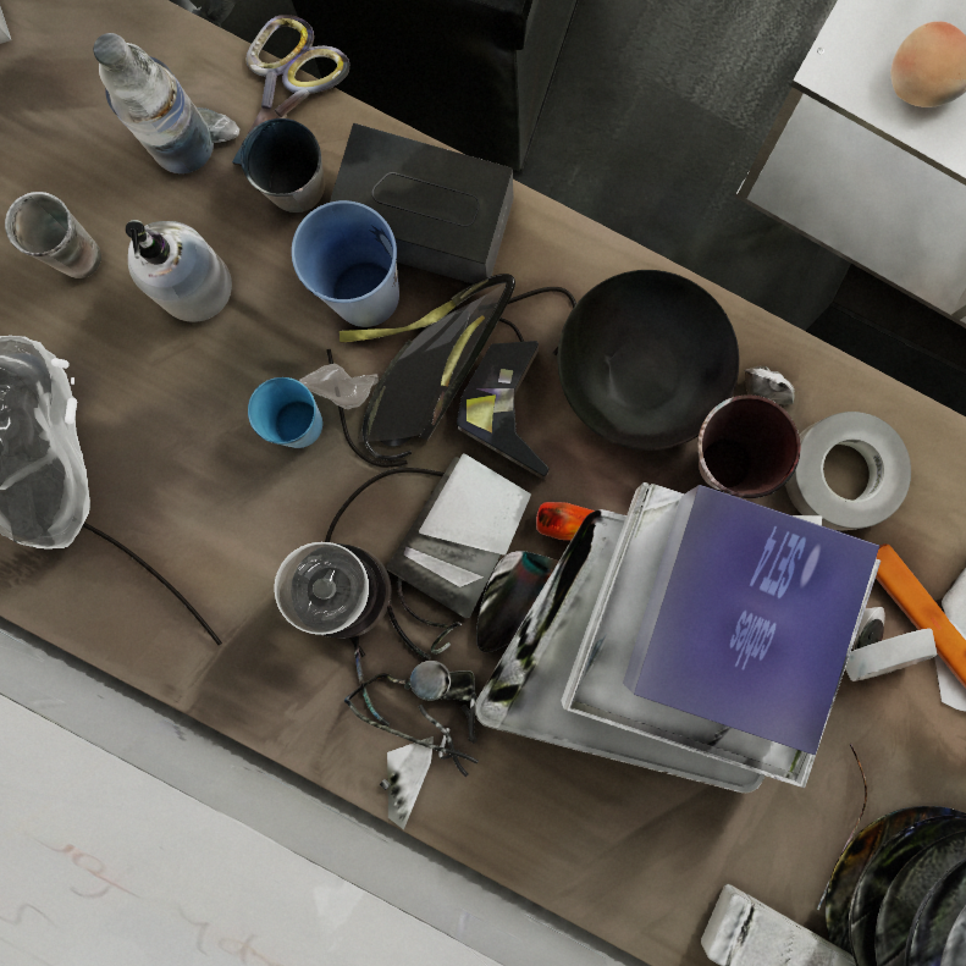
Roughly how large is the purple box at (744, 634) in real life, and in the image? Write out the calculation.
True size ≈ 17.3 cm
Edges: (717, 722), (784, 512)
Size in the image = √((784 - 717)² + (722 - 512)²) = 220 px
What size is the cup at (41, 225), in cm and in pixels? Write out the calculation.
True size ≈ 10.2 cm
Edges: (8, 209), (101, 255)
Size in the image = √((101 - 8)² + (255 - 209)²) = 104 px
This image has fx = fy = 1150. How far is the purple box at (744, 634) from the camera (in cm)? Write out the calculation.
Depth = focal length · true size / size in the image = 1150 · 17.3 / 220 = 90.4 cm
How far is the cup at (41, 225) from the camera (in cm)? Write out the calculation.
Depth = focal length · true size / size in the image = 1150 · 10.2 / 104 = 112.8 cm
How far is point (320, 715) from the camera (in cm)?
113.8
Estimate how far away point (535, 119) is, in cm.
192.4
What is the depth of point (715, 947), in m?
1.09
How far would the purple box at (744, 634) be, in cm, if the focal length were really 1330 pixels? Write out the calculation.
Depth = focal length · true size / size in the image = 1330 · 17.3 / 220 = 104.6 cm
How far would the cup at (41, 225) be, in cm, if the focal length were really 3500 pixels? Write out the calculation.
Depth = focal length · true size / size in the image = 3500 · 10.2 / 104 = 343.3 cm
